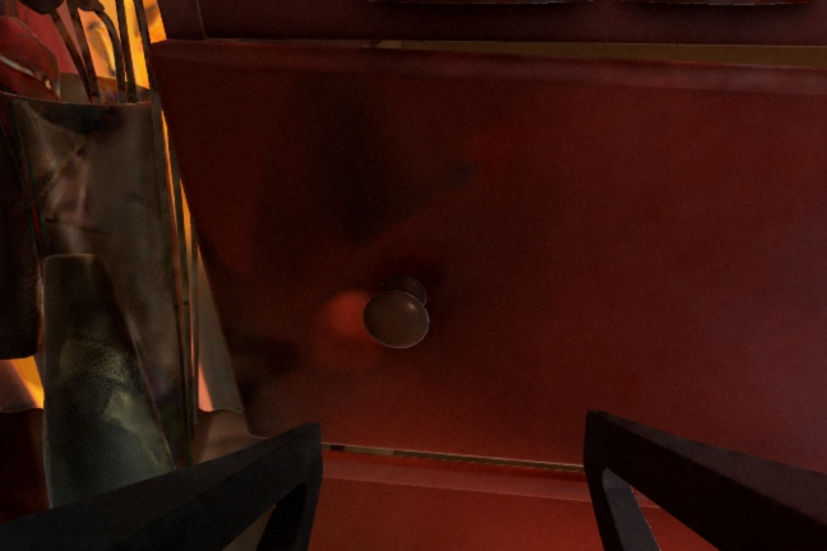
Relative to where the gripper currently aims, pixel (506, 287) lies 2.5 cm to the right and 0.3 cm up.
From the end effector fingertips to pixel (207, 212) it is 16.1 cm.
From the viewpoint of this photo, pixel (365, 439) is 29.4 cm away.
The lateral shift required before the jaws line up with pixel (365, 439) is 4.6 cm to the left.
In the gripper's forward direction, the gap from the tips to pixel (506, 287) measures 11.5 cm.
